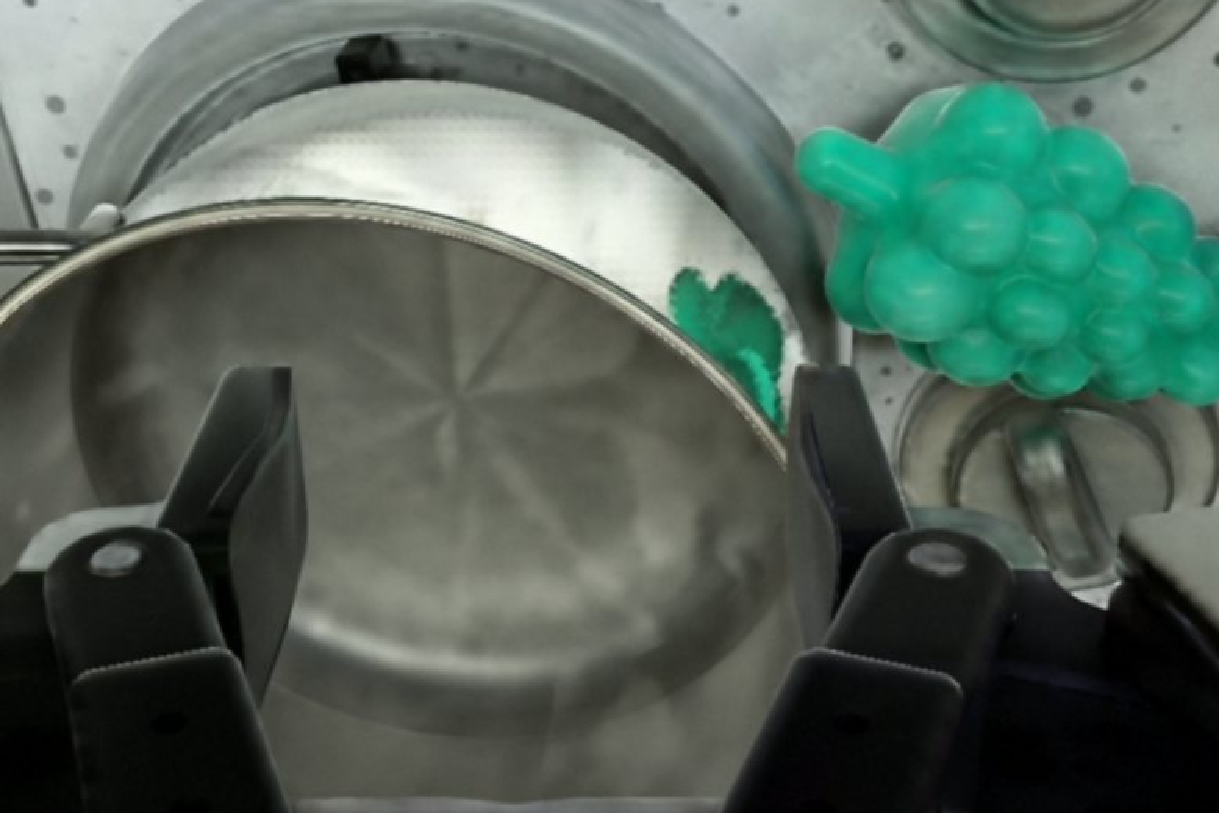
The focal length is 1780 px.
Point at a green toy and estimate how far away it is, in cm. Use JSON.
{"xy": [1013, 208], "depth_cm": 24.4}
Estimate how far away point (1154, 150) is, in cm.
27.4
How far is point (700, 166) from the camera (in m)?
0.27
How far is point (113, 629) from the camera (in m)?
0.13
